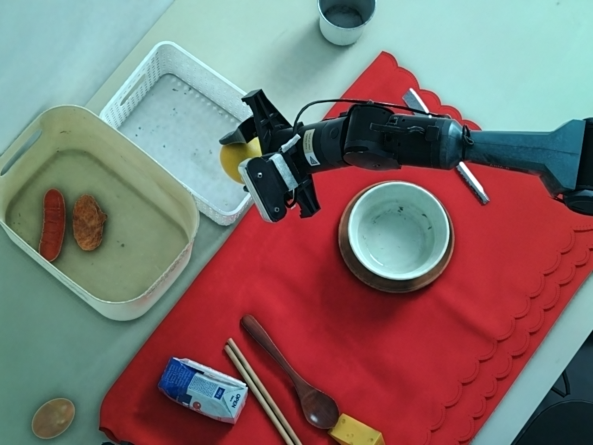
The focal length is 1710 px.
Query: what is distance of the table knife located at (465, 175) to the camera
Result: Approx. 2.24 m
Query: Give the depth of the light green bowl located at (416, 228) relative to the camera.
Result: Approx. 2.20 m
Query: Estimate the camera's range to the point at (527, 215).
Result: Approx. 2.23 m
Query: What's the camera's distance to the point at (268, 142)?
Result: Approx. 2.00 m
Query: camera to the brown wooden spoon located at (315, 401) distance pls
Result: Approx. 2.14 m
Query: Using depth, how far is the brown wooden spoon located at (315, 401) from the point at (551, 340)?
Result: Approx. 0.31 m
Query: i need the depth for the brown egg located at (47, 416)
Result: Approx. 2.08 m
